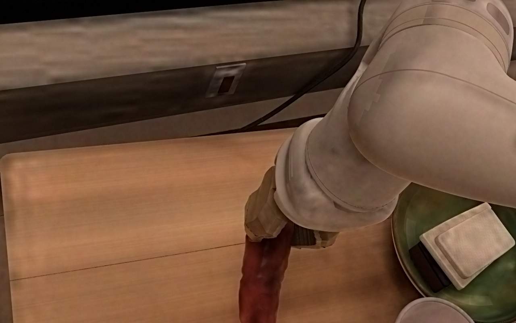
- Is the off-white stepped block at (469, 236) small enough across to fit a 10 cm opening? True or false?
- true
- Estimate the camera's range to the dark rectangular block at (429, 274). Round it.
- The camera sees the dark rectangular block at (429, 274) at a depth of 72 cm.
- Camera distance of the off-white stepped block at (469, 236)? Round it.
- From the look of it, the off-white stepped block at (469, 236) is 72 cm from the camera.
